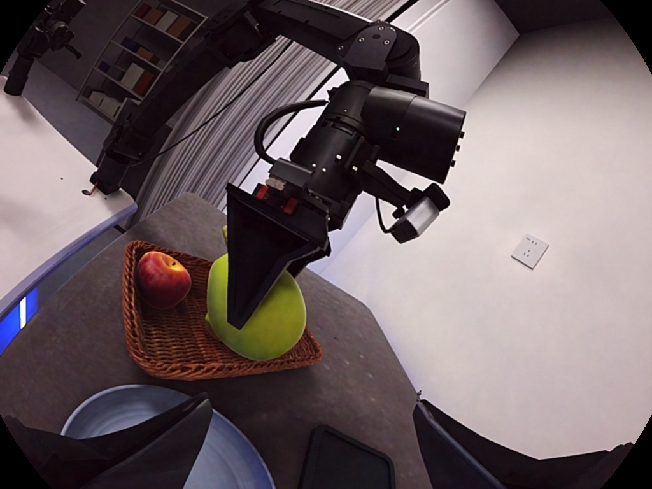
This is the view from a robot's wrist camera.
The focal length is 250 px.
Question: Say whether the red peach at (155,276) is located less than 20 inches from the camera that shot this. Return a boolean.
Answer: true

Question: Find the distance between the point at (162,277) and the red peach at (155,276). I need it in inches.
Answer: ~0.3 inches

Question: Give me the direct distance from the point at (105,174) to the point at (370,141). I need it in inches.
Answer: ~18.8 inches

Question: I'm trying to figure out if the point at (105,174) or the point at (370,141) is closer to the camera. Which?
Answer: the point at (370,141)

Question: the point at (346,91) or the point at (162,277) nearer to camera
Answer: the point at (346,91)

